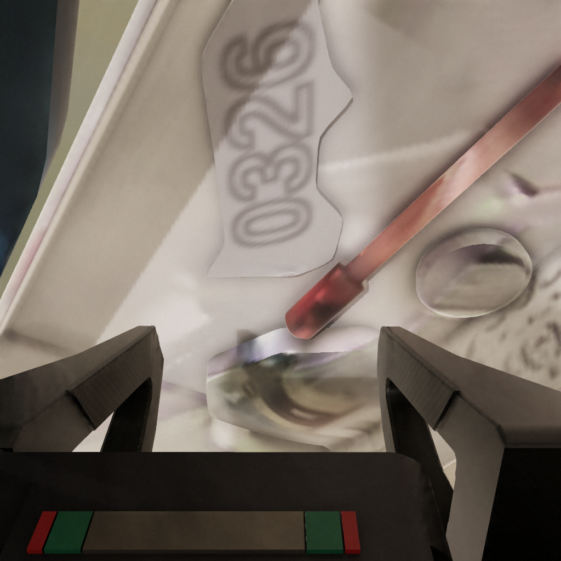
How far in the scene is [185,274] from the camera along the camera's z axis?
0.751 feet

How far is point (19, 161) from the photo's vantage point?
17.1cm

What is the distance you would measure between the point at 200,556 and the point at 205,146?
0.477 feet

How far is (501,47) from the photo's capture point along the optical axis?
17.1cm

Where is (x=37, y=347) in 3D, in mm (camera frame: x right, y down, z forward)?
(-96, 26, 255)

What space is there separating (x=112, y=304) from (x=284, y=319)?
0.212ft

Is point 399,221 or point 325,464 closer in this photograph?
point 325,464

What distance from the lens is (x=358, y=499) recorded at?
0.231 feet

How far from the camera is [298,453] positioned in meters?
0.077

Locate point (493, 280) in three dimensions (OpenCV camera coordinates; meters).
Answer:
(0.073, 0.000, 0.222)

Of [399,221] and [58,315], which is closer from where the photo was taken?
[399,221]

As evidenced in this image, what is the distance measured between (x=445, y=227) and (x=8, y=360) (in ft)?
0.552

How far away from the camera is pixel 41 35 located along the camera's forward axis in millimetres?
147

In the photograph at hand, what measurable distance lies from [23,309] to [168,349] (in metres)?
0.056

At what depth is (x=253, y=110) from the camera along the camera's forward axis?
7.12 inches

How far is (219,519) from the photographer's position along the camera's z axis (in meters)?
0.067

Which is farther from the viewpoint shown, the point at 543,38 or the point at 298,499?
the point at 543,38
